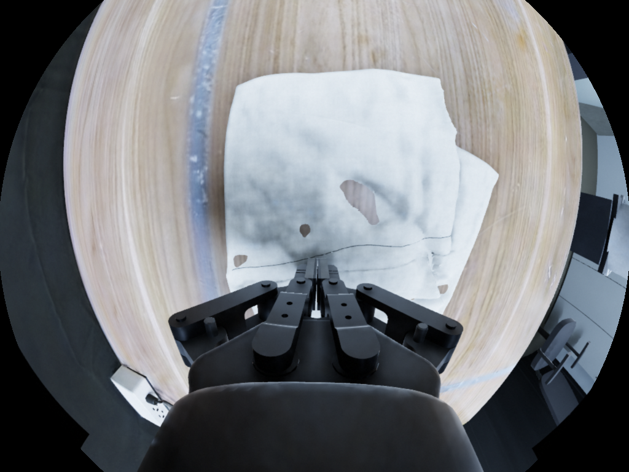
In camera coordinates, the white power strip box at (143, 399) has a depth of 0.221 meters.
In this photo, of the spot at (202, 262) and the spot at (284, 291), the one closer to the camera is the spot at (284, 291).
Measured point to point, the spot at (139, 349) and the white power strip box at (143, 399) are 0.122 meters apart.
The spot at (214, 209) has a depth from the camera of 0.160 meters.
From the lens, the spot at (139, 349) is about 0.225 meters away.
